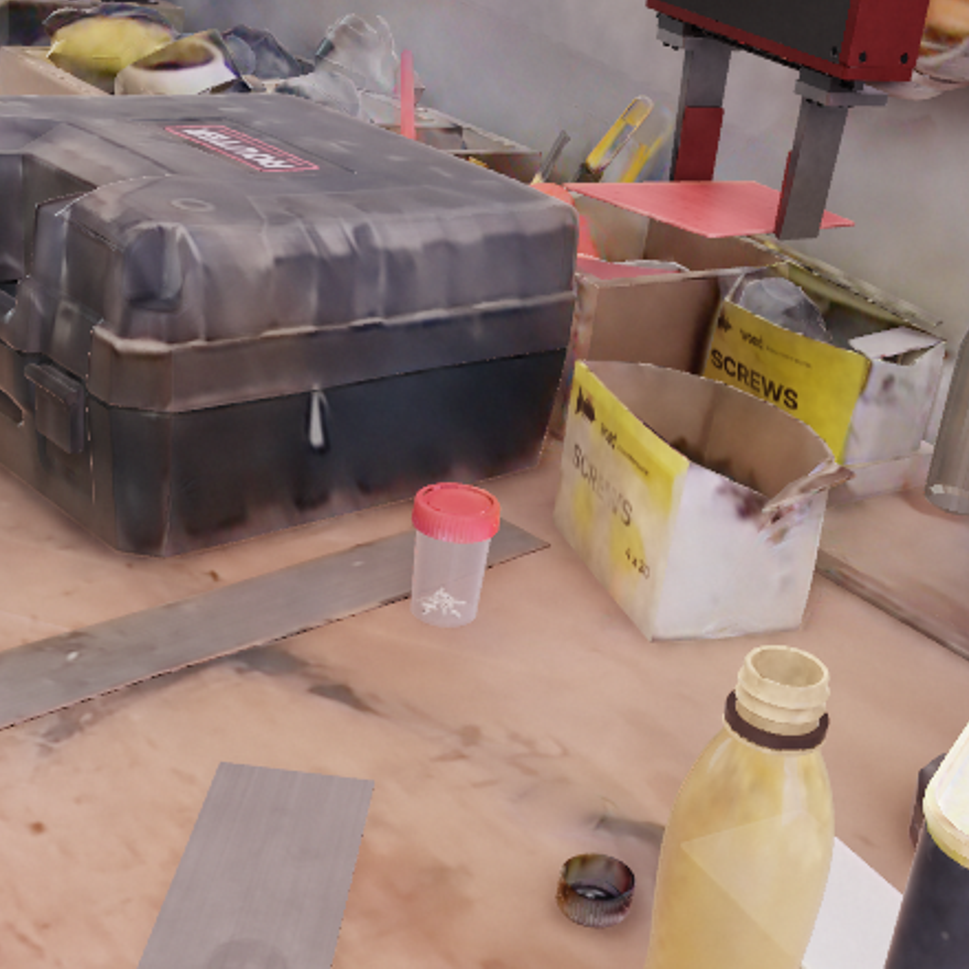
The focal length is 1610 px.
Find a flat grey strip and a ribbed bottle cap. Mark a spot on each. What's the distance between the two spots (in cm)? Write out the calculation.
Flat grey strip: at (278, 890), depth: about 60.6 cm
Ribbed bottle cap: at (595, 884), depth: about 63.7 cm
Difference across the image: about 11.8 cm
Depth difference = 63.7 - 60.6 = 3.1 cm
Straight-line distance = sqrt(difference across the image^2 + depth difference^2) = sqrt(11.8^2 + 3.1^2) = 12.2 cm
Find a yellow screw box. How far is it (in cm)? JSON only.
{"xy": [644, 476], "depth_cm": 83.8}
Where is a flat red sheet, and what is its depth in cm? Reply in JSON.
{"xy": [730, 219], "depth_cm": 78.9}
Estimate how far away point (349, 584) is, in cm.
83.7
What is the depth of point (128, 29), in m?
1.456
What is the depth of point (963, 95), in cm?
106.4
